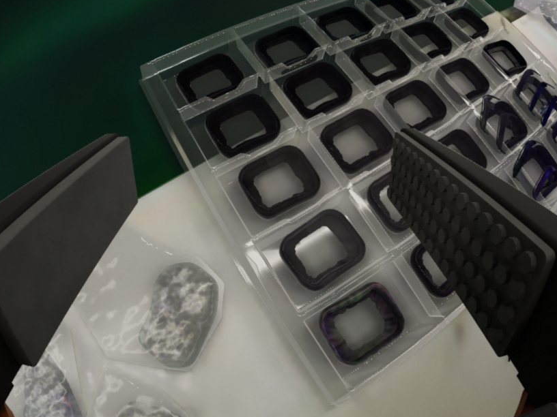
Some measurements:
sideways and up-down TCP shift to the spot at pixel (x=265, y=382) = 0.2cm right / 17.6cm down
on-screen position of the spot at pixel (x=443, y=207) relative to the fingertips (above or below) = below
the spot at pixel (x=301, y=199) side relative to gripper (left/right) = right
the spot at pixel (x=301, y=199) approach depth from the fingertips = 12.6cm
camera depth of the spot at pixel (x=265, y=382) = 21.4cm
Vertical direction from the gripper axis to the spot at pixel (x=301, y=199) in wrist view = down
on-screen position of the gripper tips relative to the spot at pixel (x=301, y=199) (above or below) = above
